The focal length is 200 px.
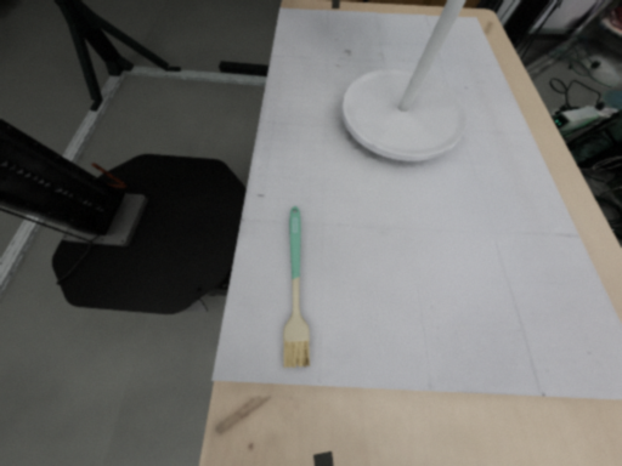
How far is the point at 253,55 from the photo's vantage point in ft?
4.676

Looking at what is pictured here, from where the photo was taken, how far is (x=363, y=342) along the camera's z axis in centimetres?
23.5

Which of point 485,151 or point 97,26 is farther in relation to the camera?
point 97,26

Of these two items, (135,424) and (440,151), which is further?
(135,424)

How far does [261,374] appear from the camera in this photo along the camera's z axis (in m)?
0.222

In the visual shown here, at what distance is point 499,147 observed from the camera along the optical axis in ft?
1.136

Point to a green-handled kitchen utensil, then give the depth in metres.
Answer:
(298,340), 0.228 metres

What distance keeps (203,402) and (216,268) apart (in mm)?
544

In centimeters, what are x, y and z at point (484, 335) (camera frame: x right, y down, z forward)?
(21.2, 12.6, 24.0)

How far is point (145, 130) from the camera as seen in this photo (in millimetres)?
1157

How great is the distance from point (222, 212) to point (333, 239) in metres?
0.483

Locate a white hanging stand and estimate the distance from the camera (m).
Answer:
[383,123], 0.321 m

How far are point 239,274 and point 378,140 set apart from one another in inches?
11.36

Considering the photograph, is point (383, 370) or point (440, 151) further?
point (440, 151)

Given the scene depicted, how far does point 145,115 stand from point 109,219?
3.357 feet

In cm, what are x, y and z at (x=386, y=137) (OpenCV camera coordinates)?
(12.0, -15.1, 31.1)

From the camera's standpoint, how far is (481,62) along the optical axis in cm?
43.0

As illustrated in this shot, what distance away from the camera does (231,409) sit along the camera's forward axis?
0.227 metres

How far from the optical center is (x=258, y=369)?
223 millimetres
